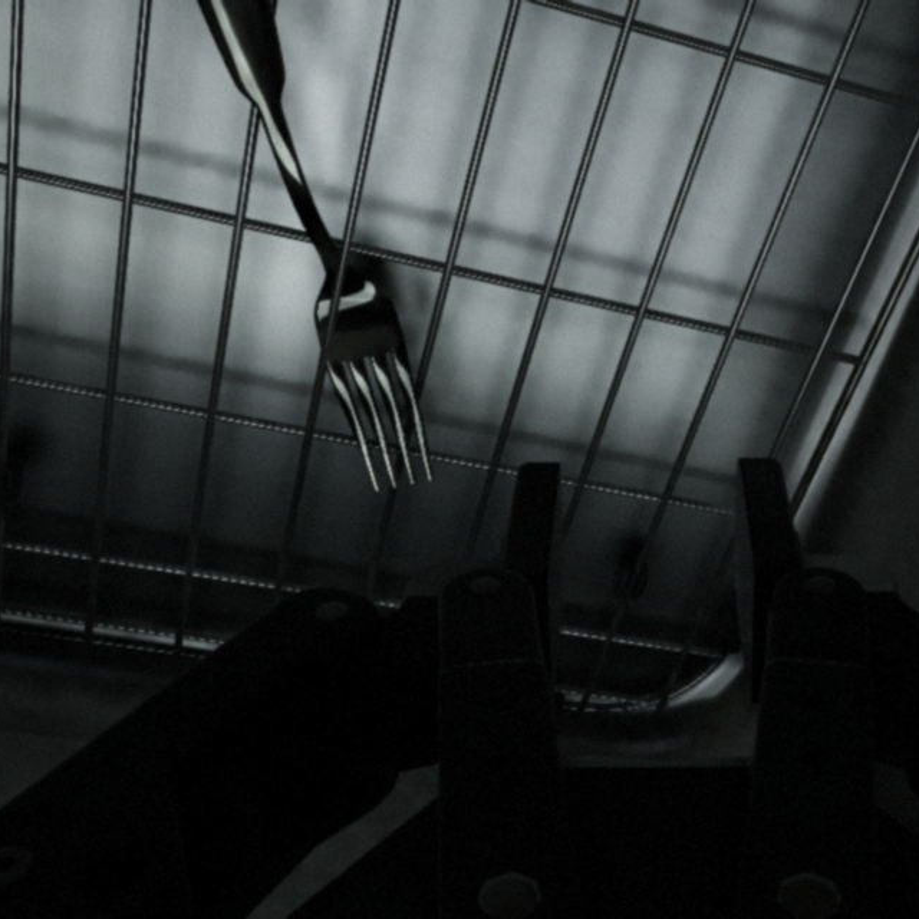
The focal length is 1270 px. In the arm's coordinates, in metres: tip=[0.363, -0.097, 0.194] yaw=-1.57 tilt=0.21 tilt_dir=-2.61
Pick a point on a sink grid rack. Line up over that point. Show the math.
Sink grid rack: pixel (728, 636)
Going straight down, the gripper lands at: (584, 159)
Gap right in the image ≈ 0.044 m
Gap up in the image ≈ -0.172 m
Image right, in the arm's axes = (cos(yaw), sin(yaw)) = (cos(-1.57), sin(-1.57)) = (0.001, -1.000)
Image up, in the arm's axes = (-sin(yaw), cos(yaw)) = (1.000, 0.001)
Move = gap right × image right + gap up × image up = 0.044 × (0.001, -1.000) + (-0.172) × (1.000, 0.001) = (-0.172, -0.044) m
New position = tip + move = (0.363, -0.097) + (-0.172, -0.044) = (0.191, -0.141) m
Distance to move = √((-0.172)² + (-0.044)²) = 0.178 m
Already lined up (within 0.02 m)? 0.178 ≥ 0.02, so no
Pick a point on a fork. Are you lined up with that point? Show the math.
Fork: pixel (244, 58)
Going straight down, the gripper lands at: (584, 159)
Gap right in the image ≈ -0.078 m
Gap up in the image ≈ 0.031 m
Image right, in the arm's axes = (cos(yaw), sin(yaw)) = (cos(-1.57), sin(-1.57)) = (0.001, -1.000)
Image up, in the arm's axes = (-sin(yaw), cos(yaw)) = (1.000, 0.001)
Move = gap right × image right + gap up × image up = -0.078 × (0.001, -1.000) + 0.031 × (1.000, 0.001) = (0.031, 0.078) m
New position = tip + move = (0.363, -0.097) + (0.031, 0.078) = (0.394, -0.019) m
Distance to move = √(0.031² + 0.078²) = 0.084 m
Lined up (within 0.02 m)? 0.084 ≥ 0.02, so no
